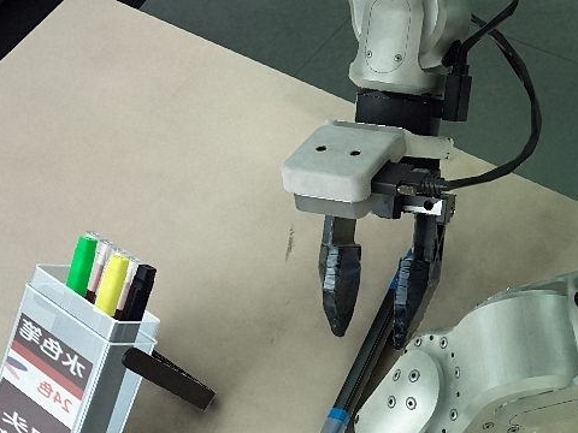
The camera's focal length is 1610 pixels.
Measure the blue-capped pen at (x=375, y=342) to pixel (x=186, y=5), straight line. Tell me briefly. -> My estimate is 155.5 cm.
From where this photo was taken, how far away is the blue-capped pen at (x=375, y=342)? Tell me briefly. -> Somewhere near 92.2 cm.
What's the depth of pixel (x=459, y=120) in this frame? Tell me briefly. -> Roughly 88.7 cm.
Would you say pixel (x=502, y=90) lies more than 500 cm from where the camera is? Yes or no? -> no
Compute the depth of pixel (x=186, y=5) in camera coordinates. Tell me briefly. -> Its depth is about 241.3 cm.
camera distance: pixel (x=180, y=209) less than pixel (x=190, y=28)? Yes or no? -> yes
